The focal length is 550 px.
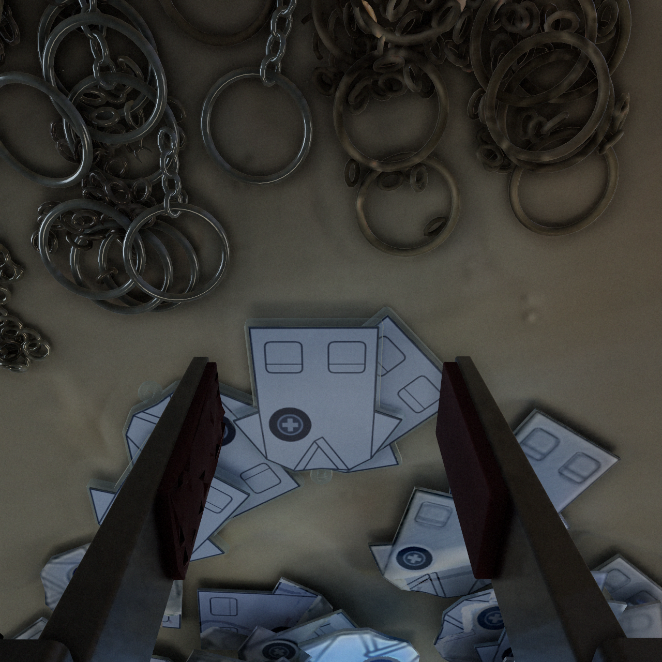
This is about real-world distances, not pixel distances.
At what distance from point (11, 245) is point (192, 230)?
48mm

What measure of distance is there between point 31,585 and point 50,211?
5.84 inches

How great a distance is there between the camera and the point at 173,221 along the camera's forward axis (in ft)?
0.455

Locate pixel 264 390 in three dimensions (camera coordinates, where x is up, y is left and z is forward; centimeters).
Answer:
(-1.7, 1.9, 15.4)

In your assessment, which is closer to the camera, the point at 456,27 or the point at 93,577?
the point at 93,577

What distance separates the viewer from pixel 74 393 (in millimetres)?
163

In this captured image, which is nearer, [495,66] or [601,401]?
[495,66]

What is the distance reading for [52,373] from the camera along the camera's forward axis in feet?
0.523

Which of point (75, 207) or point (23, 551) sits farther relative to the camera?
point (23, 551)

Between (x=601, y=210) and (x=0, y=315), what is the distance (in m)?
0.161

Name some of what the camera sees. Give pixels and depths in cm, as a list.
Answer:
- white plastic tag [316, 357]: 14.9 cm
- key ring [138, 281]: 13.6 cm

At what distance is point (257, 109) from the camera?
126mm

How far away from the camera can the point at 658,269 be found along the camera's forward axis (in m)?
0.145

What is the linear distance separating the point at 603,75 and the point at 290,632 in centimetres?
19.5

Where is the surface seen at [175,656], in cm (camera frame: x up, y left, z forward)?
(-13.2, 6.3, 22.2)

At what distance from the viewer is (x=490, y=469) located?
0.094m

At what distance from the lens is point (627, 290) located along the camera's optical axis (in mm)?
148

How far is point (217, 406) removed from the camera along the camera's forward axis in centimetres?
12.7
